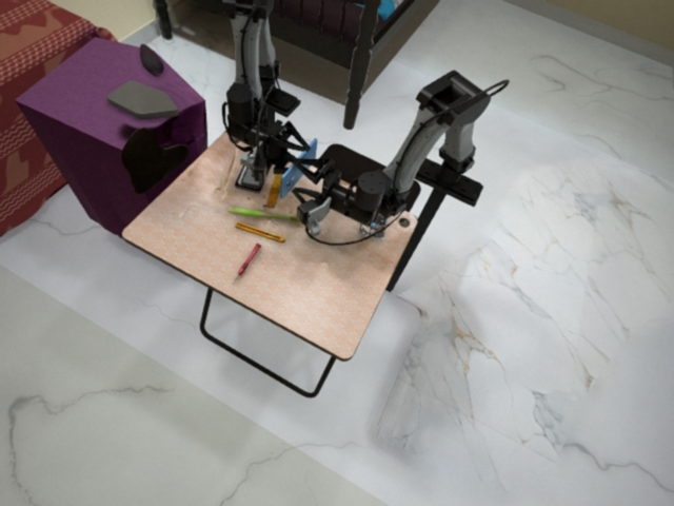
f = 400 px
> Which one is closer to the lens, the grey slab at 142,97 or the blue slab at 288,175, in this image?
The blue slab
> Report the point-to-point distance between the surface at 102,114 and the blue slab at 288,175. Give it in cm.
64.5 centimetres
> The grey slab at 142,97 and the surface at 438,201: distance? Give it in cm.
91.3 centimetres
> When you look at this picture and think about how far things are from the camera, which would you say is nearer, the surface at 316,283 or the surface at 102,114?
The surface at 316,283
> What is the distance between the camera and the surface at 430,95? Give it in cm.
74.6 centimetres
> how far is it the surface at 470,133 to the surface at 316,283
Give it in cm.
49.9 centimetres
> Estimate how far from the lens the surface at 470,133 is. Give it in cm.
91.2 centimetres
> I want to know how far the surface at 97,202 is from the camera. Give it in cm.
140.4 centimetres
